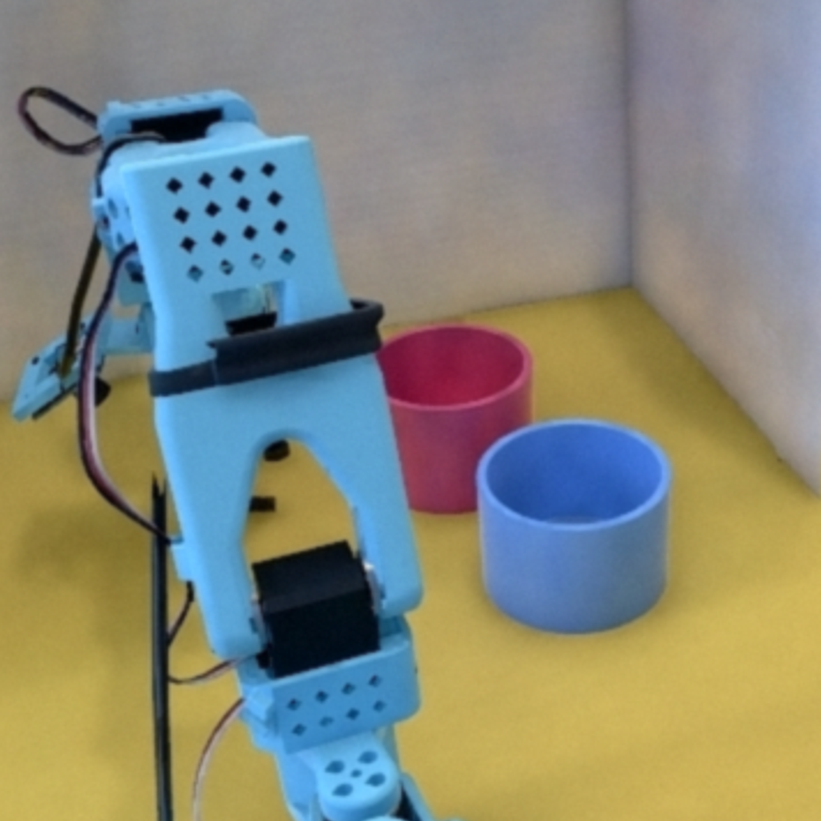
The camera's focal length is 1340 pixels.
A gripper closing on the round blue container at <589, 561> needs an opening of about 78 mm.
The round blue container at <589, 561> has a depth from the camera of 532 mm.
